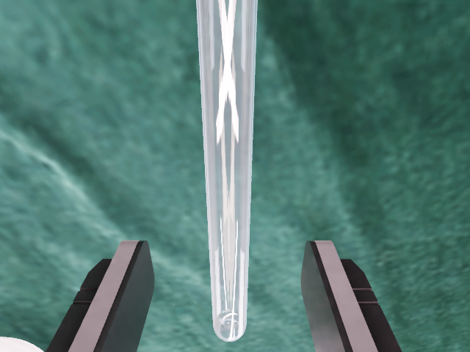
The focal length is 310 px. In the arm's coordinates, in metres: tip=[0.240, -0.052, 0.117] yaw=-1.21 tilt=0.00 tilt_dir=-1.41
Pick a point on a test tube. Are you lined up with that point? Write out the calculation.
Test tube: pixel (219, 31)
Where the gripper would land: (228, 204)
Error right in the image: about -0.003 m
Error up in the image: about 0.064 m
Image right, in the arm's axes = (cos(yaw), sin(yaw)) = (cos(-1.21), sin(-1.21)) = (0.353, -0.936)
Image up, in the arm's axes = (-sin(yaw), cos(yaw)) = (0.936, 0.353)
Move = error right * image right + error up * image up = -0.003 * (0.353, -0.936) + 0.064 * (0.936, 0.353) = (0.059, 0.025) m
New position = tip + move = (0.240, -0.052) + (0.059, 0.025) = (0.299, -0.027) m
Length of the move = sqrt(0.059^2 + 0.025^2) = 0.064 m
Lined up (within 0.02 m)? 0.064 >= 0.02, so no
